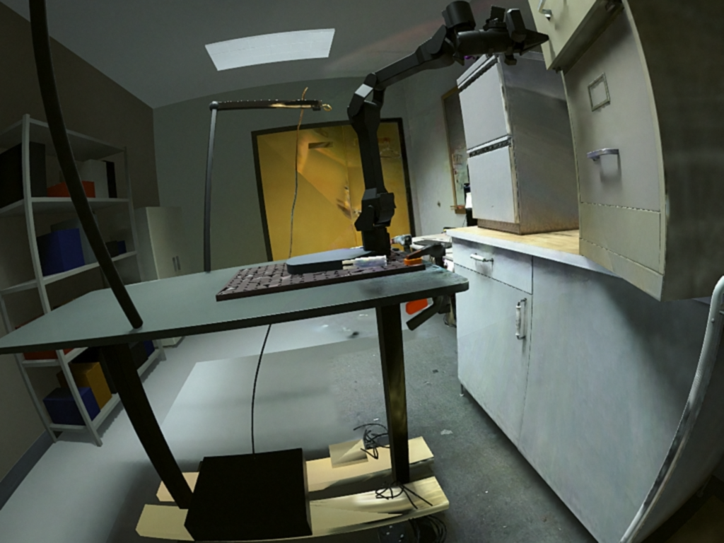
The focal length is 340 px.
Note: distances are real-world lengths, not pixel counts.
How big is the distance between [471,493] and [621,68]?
4.299ft

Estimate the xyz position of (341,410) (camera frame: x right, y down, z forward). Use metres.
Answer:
(-0.111, 0.736, 1.680)

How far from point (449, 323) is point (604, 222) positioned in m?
0.432

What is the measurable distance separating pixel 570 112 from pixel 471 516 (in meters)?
1.248

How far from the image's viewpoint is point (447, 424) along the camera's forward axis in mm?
1448

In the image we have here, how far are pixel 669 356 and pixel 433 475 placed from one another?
993mm

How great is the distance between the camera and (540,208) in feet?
3.449

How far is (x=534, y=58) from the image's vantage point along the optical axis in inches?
37.04

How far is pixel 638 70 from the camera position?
0.987ft

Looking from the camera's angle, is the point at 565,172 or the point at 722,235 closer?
the point at 722,235

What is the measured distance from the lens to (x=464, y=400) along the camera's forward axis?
1.617 meters

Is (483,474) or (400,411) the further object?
(483,474)

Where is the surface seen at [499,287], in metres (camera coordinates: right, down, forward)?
(0.490, 0.057, 1.133)

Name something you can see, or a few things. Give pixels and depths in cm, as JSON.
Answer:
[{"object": "cabinet", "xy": [507, 314], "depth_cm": 109.9}]

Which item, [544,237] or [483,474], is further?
[483,474]

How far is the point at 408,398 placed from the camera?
172.1cm

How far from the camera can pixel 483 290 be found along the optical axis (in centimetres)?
125.6

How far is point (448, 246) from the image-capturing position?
7.721 ft
